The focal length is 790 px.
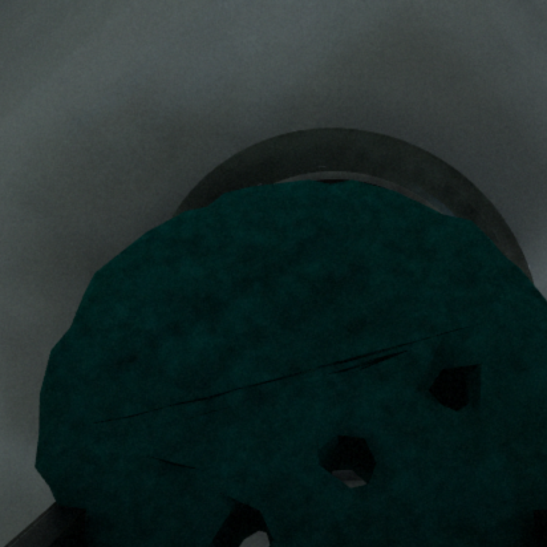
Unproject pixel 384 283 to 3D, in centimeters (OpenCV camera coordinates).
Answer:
(2.0, 0.2, 14.3)

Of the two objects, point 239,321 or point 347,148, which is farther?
point 347,148

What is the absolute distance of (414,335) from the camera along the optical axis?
139 millimetres

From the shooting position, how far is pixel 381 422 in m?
0.134

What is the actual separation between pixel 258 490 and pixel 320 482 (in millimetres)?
11

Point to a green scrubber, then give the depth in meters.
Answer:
(410, 327), 0.139 meters

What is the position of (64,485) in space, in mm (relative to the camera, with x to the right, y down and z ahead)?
(-35, 36, 135)

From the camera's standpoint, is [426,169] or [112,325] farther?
[426,169]

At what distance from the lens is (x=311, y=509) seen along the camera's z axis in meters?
0.129

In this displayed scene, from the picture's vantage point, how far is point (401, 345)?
0.139 meters

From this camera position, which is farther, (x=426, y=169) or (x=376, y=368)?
(x=426, y=169)

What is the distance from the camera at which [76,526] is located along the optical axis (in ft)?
0.415

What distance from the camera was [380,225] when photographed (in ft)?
0.485

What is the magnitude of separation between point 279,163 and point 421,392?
0.348 ft

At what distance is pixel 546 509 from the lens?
12.7 centimetres

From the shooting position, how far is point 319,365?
137 millimetres

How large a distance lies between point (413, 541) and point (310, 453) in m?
0.022

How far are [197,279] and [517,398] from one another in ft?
0.198
